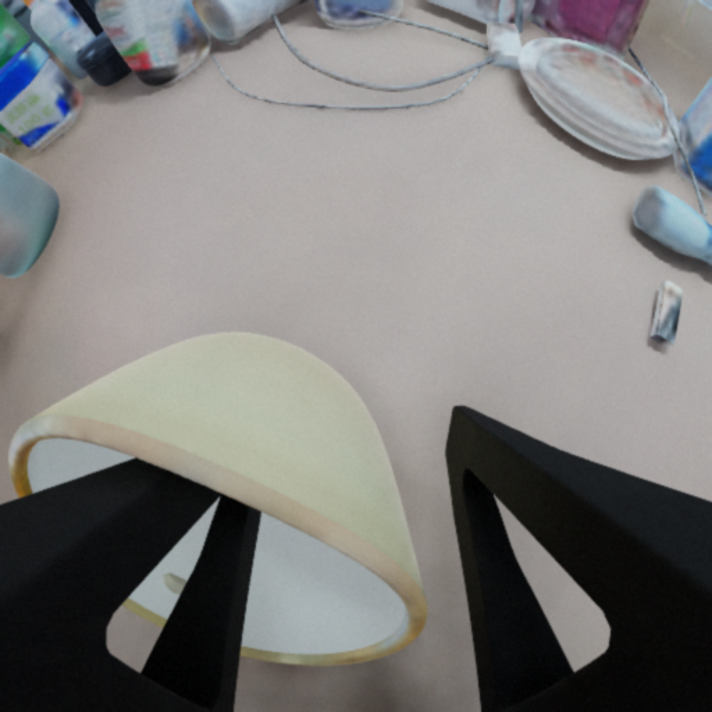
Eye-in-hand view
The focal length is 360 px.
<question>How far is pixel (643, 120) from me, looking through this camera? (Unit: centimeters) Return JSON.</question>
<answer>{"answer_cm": 12.1}</answer>
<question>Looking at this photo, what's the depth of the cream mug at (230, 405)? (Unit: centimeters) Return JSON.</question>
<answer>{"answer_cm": 4.7}</answer>
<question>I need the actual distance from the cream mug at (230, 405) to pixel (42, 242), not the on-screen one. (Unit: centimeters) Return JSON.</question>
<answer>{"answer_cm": 22.9}</answer>
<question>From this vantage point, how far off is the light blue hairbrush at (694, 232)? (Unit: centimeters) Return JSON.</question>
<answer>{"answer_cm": 9.8}</answer>
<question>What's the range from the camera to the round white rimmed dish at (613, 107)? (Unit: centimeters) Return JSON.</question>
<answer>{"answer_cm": 12.4}</answer>
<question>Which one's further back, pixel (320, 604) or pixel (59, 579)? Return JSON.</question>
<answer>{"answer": "pixel (320, 604)"}</answer>
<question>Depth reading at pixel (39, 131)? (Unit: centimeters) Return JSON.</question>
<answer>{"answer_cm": 17.9}</answer>
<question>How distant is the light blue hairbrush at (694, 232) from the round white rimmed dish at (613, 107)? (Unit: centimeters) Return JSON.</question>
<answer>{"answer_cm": 8.5}</answer>
